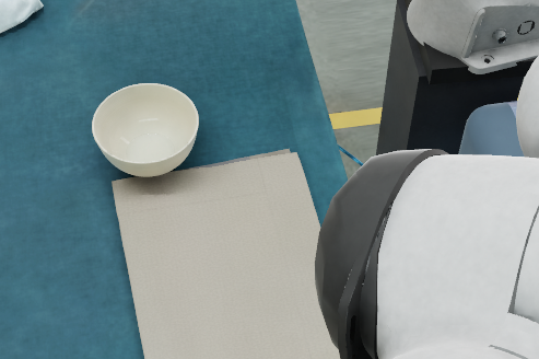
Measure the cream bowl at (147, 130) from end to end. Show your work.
Real span ≈ 11.9 cm
Edges: (94, 116), (194, 141)
Span in the image = √((194 − 94)² + (141 − 116)²) = 103 px
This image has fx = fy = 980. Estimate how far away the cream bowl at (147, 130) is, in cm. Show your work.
Depth = focal length × real span ÷ span in the image = 980 × 11.9 ÷ 103 = 113.2 cm
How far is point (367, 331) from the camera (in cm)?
40.7
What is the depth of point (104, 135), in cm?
110.7
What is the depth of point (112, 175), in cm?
111.2
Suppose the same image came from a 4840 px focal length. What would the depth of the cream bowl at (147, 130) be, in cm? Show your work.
Depth = focal length × real span ÷ span in the image = 4840 × 11.9 ÷ 103 = 559.2 cm
